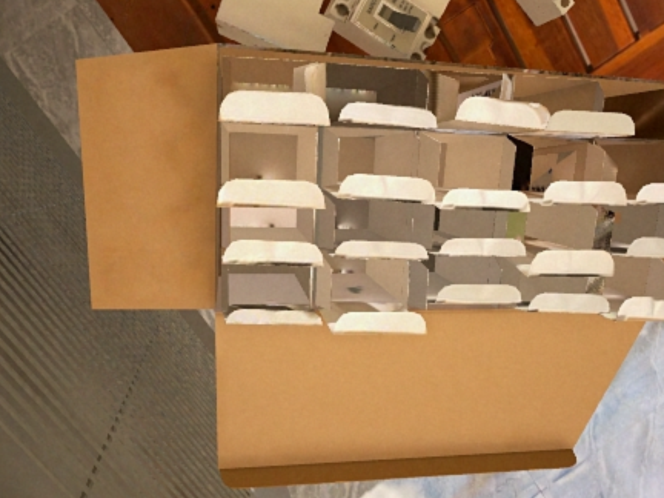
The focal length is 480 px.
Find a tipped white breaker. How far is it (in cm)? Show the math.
Pixel: (249, 13)
Opposite edges: (221, 1), (319, 10)
Size in the image = √((319 - 221)² + (10 - 1)²) = 98 px
True size ≈ 6.9 cm
Distance from the camera = focal length · true size / size in the image = 480 · 6.9 / 98 = 33.8 cm
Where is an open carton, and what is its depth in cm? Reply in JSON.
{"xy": [275, 85], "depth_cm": 37.9}
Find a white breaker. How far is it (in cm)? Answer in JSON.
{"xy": [388, 9], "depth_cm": 33.6}
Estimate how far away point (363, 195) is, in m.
0.278
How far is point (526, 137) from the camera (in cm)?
32.9
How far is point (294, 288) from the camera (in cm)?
36.3
